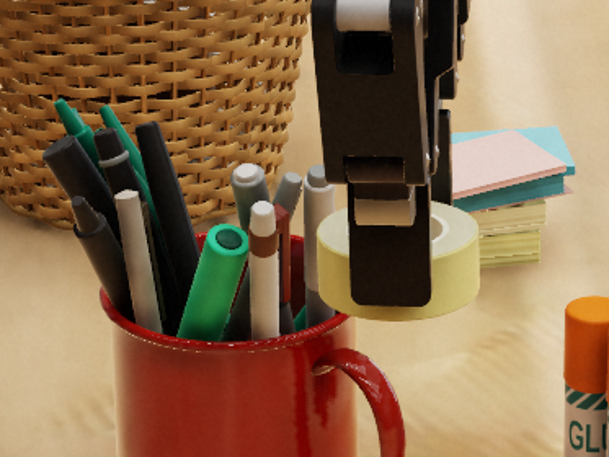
Between the wicker basket at (268, 121) and the red mug at (253, 407), the one that comes first in depth is the red mug.
The distance between the camera and the white pen at (141, 244) comes out to 102 centimeters.
The vector from the wicker basket at (268, 121) to the red mug at (253, 407) has a length of 28 centimeters.
The photo places the point at (198, 157) at a depth of 126 centimeters.
